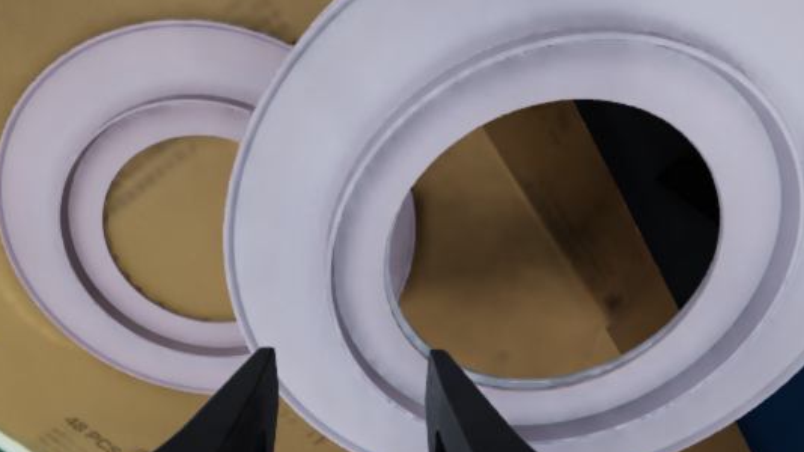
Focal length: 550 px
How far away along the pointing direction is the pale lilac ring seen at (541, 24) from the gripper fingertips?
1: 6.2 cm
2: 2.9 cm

1

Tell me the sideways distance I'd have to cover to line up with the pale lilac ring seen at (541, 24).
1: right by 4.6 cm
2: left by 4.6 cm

1

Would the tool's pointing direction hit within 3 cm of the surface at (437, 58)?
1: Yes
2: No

2

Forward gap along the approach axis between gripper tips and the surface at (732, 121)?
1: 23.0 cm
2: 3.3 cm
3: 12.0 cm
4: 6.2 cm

4

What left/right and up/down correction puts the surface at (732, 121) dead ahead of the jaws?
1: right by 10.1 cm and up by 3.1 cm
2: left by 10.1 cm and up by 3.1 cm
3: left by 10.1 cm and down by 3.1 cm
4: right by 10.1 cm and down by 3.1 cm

1

